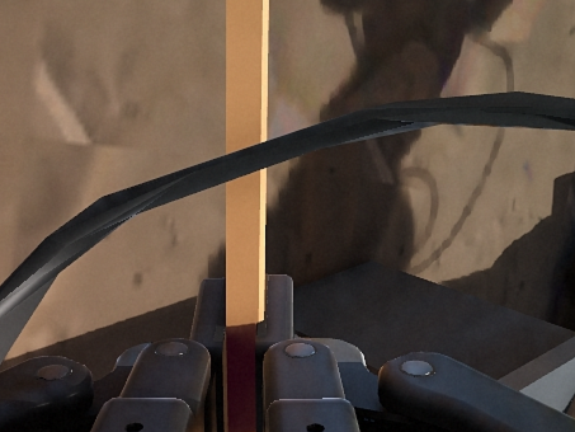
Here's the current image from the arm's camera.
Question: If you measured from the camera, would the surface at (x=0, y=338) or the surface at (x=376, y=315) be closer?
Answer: The surface at (x=0, y=338)

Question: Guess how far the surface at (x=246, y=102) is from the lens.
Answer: 0.137 meters

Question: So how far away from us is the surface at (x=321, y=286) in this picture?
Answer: 0.608 meters

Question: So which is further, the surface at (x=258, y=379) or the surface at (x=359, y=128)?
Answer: The surface at (x=258, y=379)

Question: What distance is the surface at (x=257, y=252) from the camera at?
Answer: 0.145 meters

